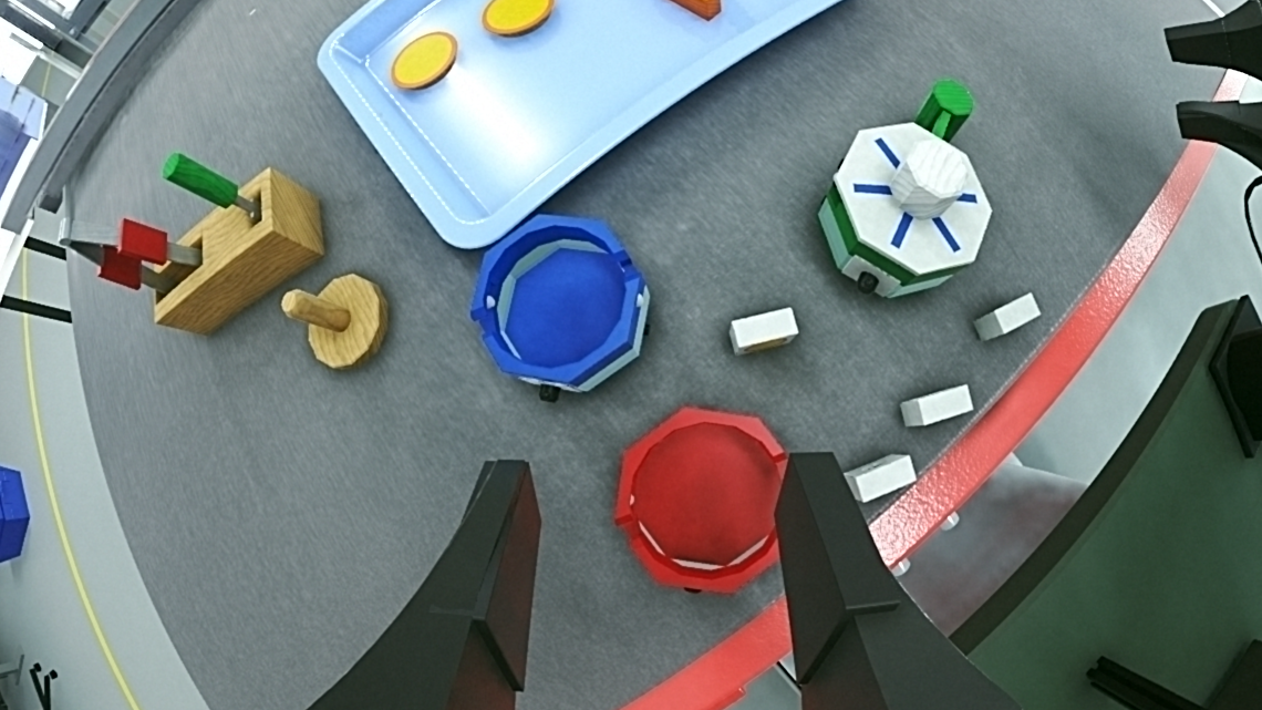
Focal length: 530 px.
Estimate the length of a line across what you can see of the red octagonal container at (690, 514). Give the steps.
True size ≈ 7.8 cm
Edges: (692, 592), (708, 409)
Size in pixels = √((708 − 692)² + (592 − 409)²) = 184 px
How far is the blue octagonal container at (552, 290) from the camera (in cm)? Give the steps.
True size ≈ 8.3 cm
Edges: (509, 234), (610, 376)
Size in pixels = √((610 − 509)² + (376 − 234)²) = 174 px
Depth = focal length × true size / size in pixels = 530 × 8.3 / 174 = 25.3 cm
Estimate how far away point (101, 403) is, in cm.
33.8
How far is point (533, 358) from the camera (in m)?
0.271
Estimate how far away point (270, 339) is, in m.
0.310
